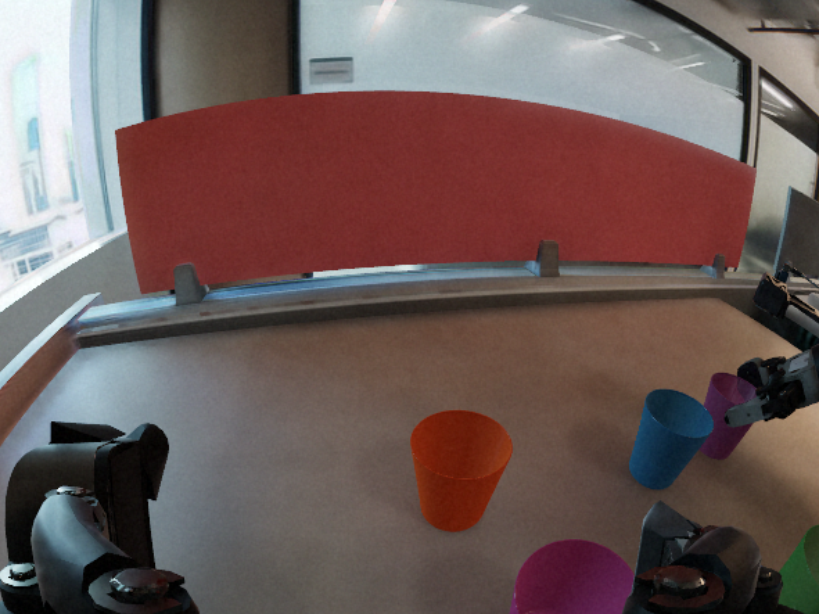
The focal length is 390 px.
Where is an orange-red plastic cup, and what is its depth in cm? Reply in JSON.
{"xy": [460, 452], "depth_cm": 34.0}
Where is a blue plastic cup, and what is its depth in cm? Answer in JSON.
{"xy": [686, 420], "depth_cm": 32.9}
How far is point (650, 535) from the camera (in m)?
0.068
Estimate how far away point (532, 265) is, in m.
0.751
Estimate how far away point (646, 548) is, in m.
0.069
